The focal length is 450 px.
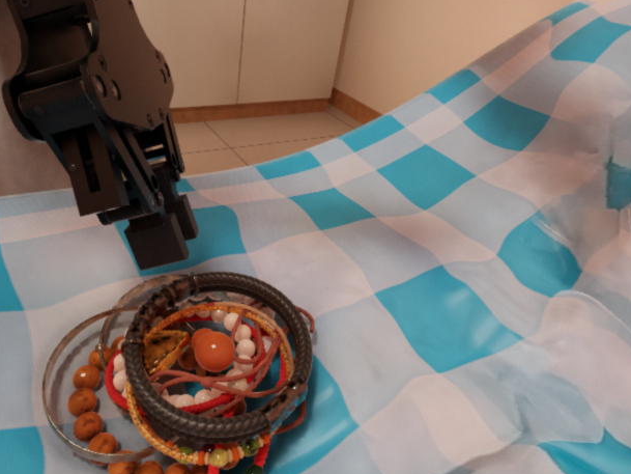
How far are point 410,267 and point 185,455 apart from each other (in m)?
0.160

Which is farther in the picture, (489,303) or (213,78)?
(213,78)

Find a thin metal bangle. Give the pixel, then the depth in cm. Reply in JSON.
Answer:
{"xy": [49, 368], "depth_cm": 16.8}

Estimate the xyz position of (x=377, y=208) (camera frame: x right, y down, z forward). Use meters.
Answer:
(0.041, -0.020, 0.314)

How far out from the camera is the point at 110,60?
0.127 m

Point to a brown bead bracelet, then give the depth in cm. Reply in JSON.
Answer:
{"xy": [83, 424], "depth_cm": 16.3}

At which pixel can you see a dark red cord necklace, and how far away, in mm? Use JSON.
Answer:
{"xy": [155, 365], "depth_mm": 171}

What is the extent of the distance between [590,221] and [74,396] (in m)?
0.307

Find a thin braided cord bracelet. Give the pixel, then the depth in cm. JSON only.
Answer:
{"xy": [251, 445], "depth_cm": 16.4}

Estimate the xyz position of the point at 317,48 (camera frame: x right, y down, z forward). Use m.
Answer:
(0.003, -0.778, 1.797)

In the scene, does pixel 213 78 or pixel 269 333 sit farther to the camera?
pixel 213 78

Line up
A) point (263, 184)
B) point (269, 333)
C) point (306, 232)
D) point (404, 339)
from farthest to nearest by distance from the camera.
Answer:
point (263, 184) → point (306, 232) → point (404, 339) → point (269, 333)

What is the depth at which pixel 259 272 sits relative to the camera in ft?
0.828

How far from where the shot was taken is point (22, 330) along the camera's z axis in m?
0.181

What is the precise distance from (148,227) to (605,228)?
27.7 centimetres

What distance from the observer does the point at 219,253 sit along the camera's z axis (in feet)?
0.825

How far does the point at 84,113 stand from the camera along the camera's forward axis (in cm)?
11.8

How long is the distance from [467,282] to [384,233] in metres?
0.060

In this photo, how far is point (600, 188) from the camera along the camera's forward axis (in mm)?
315

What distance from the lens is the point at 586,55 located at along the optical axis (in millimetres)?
398

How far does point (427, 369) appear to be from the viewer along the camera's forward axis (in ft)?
0.735
